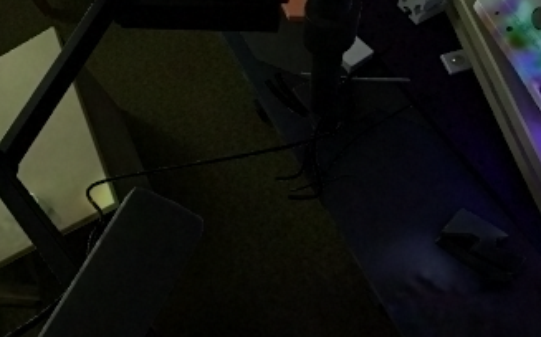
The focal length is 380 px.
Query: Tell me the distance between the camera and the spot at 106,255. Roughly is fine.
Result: 5 inches
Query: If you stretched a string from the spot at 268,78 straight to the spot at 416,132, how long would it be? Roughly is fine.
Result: 8 inches
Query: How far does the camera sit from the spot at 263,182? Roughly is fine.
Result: 50 inches
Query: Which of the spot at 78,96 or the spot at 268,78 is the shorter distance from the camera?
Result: The spot at 268,78
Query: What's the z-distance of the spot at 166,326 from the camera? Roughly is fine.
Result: 44 inches
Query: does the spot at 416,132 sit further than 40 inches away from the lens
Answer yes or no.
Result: No
